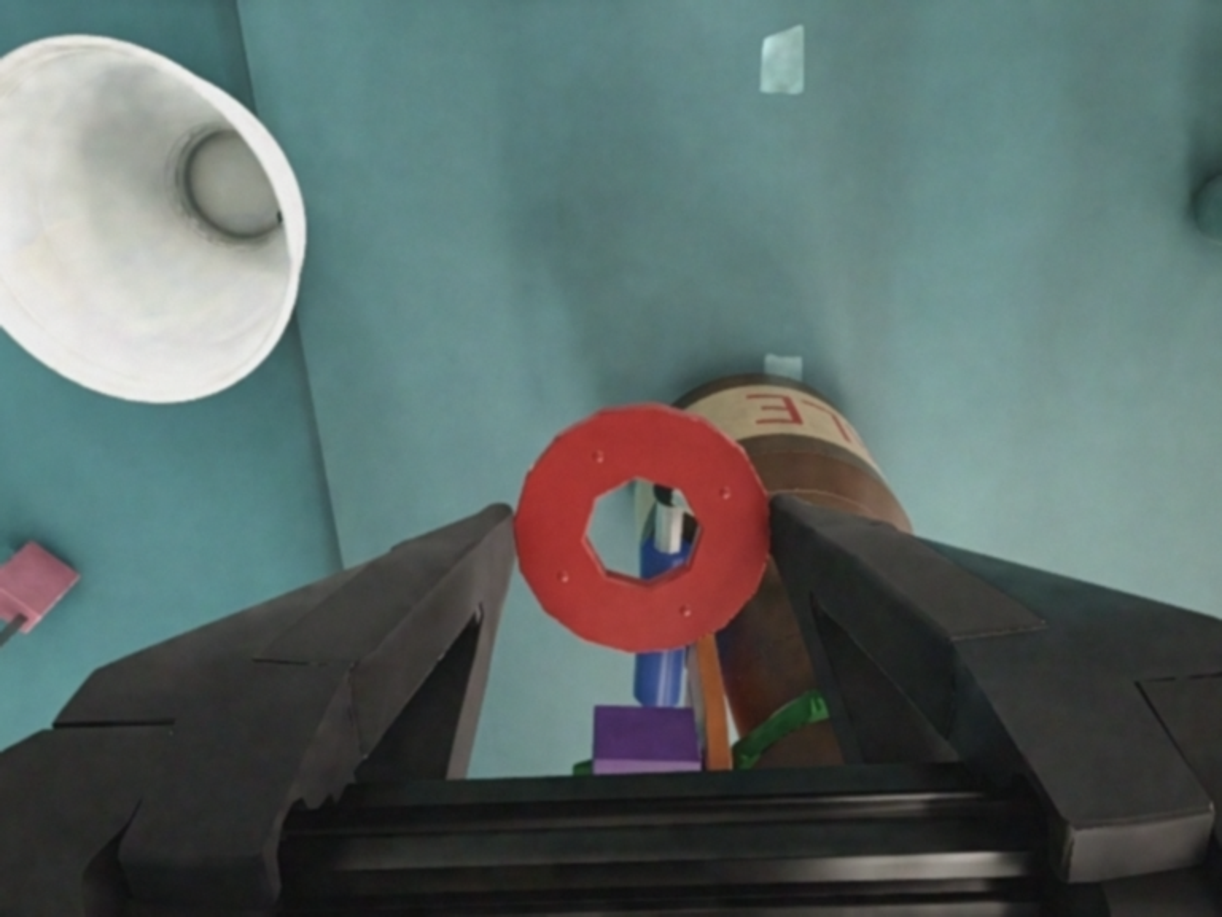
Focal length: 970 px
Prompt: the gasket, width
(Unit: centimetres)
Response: About 4.3 centimeters.

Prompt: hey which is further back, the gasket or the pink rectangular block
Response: The pink rectangular block.

